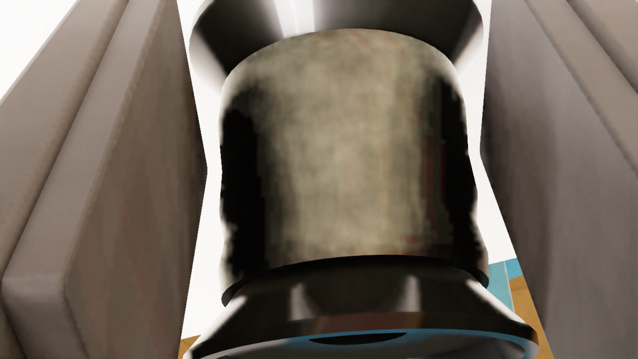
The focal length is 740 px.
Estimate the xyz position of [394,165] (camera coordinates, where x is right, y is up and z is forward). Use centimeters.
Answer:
(0.6, 0.1, 6.0)

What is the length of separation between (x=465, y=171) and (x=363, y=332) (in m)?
0.021

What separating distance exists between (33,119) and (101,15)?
0.052 feet

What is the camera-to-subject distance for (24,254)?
0.122 ft

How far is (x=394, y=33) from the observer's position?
66 millimetres

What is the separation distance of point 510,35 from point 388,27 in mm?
11

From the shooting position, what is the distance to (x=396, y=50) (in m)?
0.065

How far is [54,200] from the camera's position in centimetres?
4.1

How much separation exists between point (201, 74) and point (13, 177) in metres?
0.039

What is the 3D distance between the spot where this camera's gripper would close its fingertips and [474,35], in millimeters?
14

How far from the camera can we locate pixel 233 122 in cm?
6.8

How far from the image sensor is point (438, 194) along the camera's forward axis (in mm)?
61

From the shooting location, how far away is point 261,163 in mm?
63

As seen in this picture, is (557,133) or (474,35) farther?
(474,35)

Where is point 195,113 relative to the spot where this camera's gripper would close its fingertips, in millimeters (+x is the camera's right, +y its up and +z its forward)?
(-15, -4, 1)

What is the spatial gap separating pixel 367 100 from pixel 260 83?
10 mm

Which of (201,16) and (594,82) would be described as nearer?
(594,82)

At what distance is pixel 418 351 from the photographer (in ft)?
0.243

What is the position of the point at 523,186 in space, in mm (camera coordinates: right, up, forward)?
(17, -1, 63)

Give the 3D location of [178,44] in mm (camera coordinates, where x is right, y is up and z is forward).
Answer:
(-13, 13, 69)

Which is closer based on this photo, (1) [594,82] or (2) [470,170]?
(1) [594,82]

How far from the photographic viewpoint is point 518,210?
65 mm
